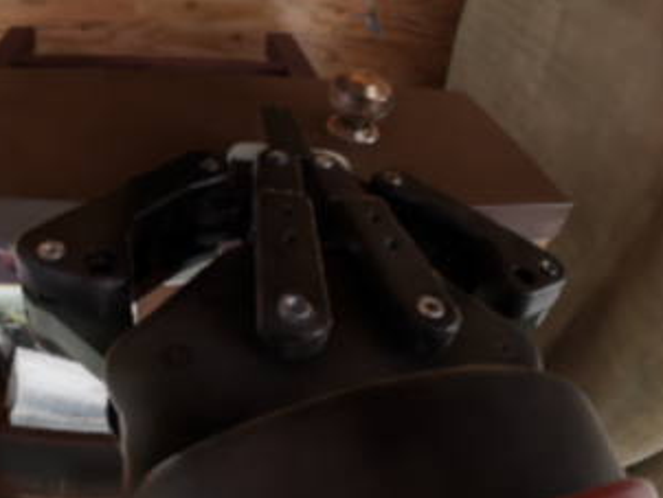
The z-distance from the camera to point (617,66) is 47.3 cm.
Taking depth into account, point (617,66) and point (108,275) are 58.1 cm apart.
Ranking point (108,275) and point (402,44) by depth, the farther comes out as point (402,44).
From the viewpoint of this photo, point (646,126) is 45.3 cm away.
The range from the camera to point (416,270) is 9.3 cm.
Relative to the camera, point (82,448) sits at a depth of 21.7 cm.
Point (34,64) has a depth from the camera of 50.8 cm.
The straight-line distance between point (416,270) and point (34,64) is 62.2 cm.
